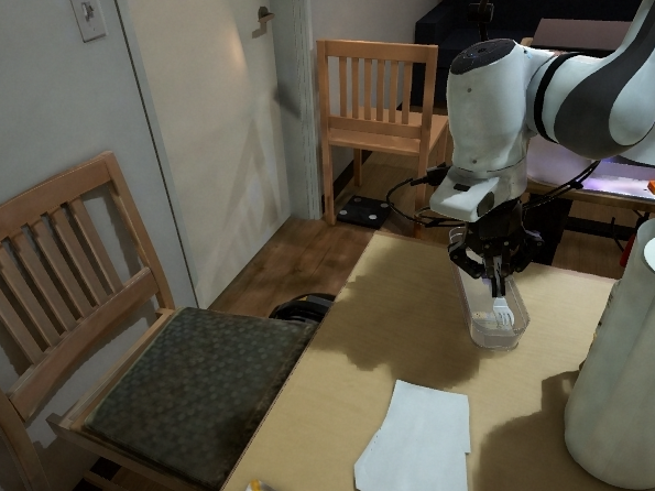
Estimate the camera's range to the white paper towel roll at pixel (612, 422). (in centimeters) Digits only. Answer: 50
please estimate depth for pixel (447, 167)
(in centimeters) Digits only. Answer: 69
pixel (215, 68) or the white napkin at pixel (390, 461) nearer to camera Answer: white napkin at pixel (390, 461)
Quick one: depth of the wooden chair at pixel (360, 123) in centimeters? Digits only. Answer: 199
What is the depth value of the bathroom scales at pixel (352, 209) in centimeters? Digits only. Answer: 241
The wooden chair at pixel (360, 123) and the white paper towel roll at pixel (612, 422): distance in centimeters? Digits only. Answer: 165
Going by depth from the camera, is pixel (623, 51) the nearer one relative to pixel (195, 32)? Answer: Yes.
